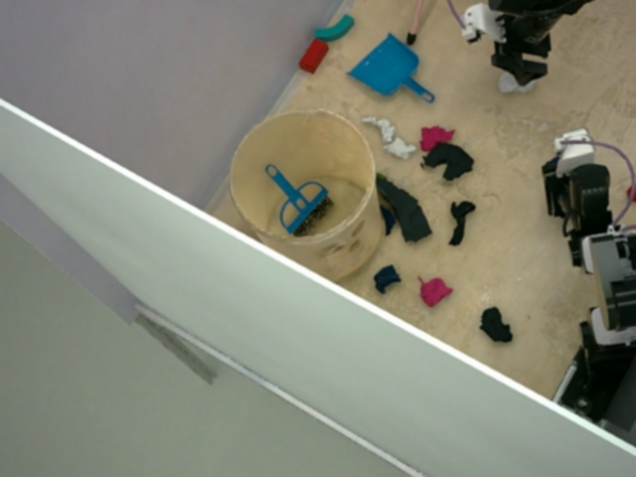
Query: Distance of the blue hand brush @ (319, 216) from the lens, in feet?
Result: 5.8 feet
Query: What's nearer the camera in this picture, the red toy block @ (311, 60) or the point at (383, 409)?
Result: The point at (383, 409)
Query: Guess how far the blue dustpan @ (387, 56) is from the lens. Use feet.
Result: 6.2 feet
